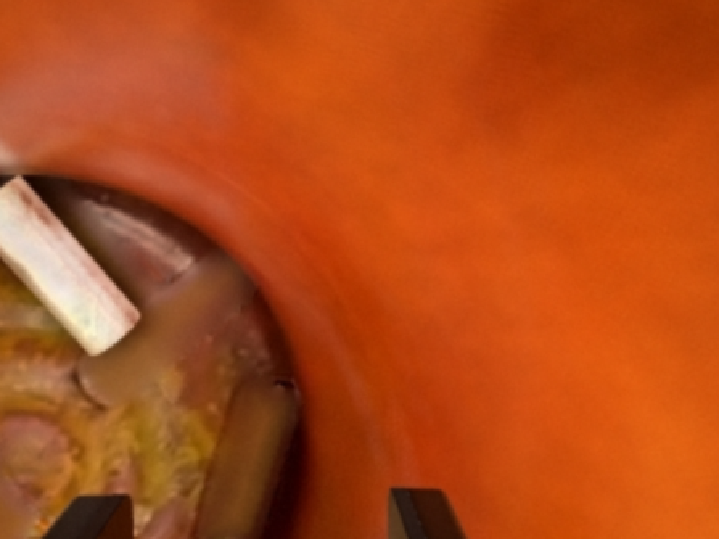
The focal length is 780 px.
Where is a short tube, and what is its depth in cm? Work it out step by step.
Location: (37, 266)
Endpoints: (29, 289), (80, 244)
Apparent size = √((80 − 29)² + (289 − 244)²) = 68 px
Actual size ≈ 2.2 cm
Distance from the camera = focal length × actual size ÷ apparent size = 780 × 2.2 ÷ 68 = 25.2 cm
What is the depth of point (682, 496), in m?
0.142
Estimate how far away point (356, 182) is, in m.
0.167
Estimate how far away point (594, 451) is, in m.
0.159
